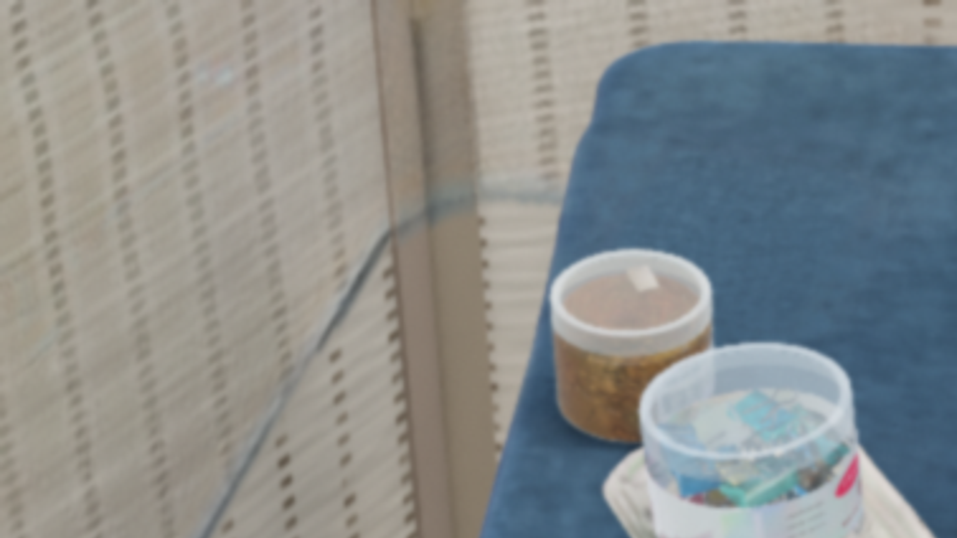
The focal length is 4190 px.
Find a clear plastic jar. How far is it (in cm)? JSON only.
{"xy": [762, 516], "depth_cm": 190.4}
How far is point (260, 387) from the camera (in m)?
2.706
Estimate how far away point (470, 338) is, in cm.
284.7
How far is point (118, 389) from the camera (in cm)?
258.4
